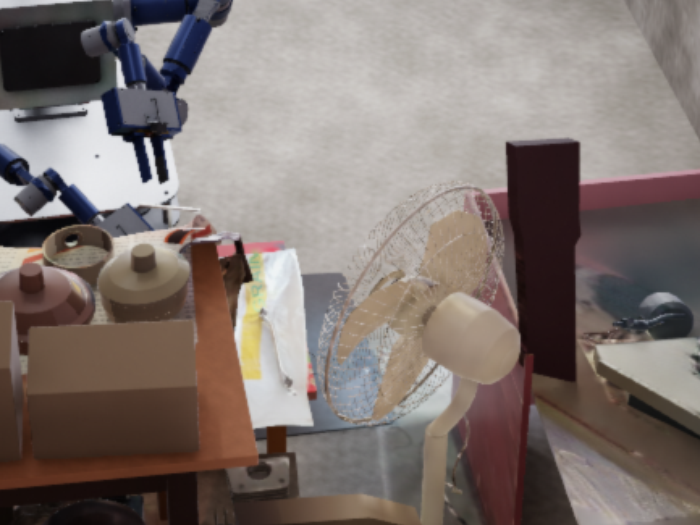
Check which of the pale grey slab at (695,378) and the brown box at (83,382) is farther from the camera. Answer in a sentence.
The pale grey slab is the more distant one.

Depth ordering question: the olive-beige domed cylinder at (149,273) in front of the point at (236,475) relative to the camera? Write 1 for yes and 0 for no.
1

Tell me the distance from the viewpoint to the point at (177,283). Tell me briefly.
Somewhere near 3.68 m.

